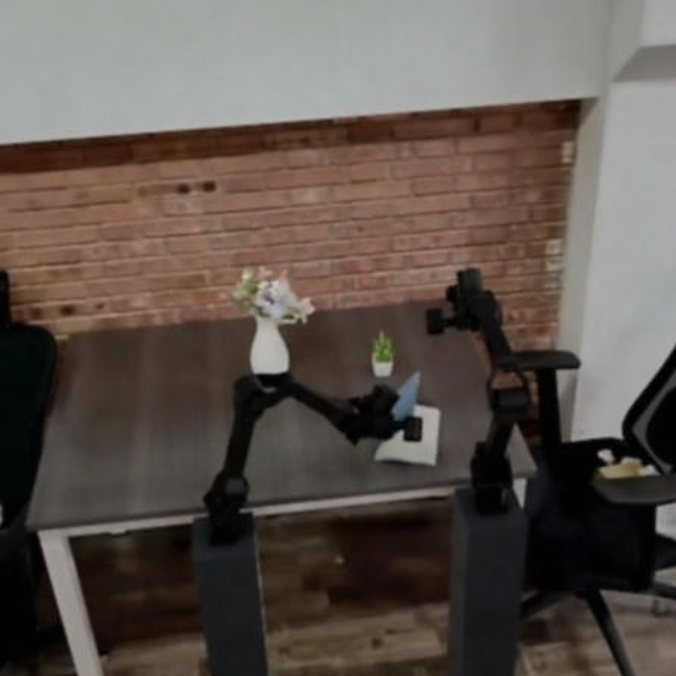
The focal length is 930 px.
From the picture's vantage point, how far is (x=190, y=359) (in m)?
2.731

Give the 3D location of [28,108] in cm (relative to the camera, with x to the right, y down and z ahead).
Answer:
(-79.1, -58.6, 233.3)

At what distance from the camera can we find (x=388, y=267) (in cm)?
289.0

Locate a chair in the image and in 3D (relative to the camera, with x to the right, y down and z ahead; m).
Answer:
(578, 549), at (0.638, 0.561, 2.500)

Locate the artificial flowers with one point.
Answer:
[258, 302]

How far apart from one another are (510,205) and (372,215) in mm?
429

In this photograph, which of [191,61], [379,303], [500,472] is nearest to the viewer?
[500,472]

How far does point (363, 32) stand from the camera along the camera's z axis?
234.9cm

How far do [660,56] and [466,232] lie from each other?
0.787 meters

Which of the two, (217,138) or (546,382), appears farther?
(546,382)

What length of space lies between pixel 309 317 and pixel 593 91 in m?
1.065

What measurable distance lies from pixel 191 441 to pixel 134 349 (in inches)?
19.57

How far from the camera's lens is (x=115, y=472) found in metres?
2.319

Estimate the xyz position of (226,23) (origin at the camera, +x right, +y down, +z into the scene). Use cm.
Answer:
(-27.9, -78.8, 228.9)

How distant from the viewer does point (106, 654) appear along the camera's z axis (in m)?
2.803

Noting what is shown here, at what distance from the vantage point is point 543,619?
112.80 inches

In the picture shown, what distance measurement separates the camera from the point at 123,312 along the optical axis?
2849 millimetres

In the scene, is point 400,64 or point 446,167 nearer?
point 400,64

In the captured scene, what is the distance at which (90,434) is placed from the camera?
2.451 m
